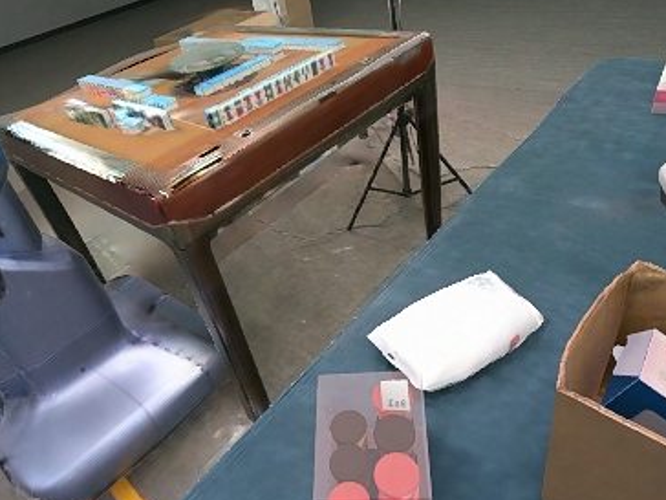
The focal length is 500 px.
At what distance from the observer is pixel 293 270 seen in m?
1.876

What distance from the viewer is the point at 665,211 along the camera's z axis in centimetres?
66.0

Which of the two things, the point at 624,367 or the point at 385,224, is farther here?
the point at 385,224

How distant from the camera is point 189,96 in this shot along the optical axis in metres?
1.362

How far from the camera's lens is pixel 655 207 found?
2.193 feet

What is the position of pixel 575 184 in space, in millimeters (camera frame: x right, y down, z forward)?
(357, -98, 740)

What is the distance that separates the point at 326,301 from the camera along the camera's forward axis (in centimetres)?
171.4

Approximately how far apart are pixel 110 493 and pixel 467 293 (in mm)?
1177

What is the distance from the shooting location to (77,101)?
58.95 inches

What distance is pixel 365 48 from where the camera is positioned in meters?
1.448

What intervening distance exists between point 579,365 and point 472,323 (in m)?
0.161

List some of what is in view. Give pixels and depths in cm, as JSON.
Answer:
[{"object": "white soft package", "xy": [438, 334], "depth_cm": 50.5}, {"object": "clear box", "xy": [354, 431], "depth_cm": 38.7}]

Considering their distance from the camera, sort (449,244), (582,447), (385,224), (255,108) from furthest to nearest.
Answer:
(385,224), (255,108), (449,244), (582,447)

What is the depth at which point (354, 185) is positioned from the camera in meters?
2.296

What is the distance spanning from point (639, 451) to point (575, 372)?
0.064 metres

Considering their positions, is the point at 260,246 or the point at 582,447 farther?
the point at 260,246

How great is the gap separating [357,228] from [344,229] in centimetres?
5.3

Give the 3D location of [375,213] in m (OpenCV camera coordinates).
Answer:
(0.179, -0.155, 2.091)
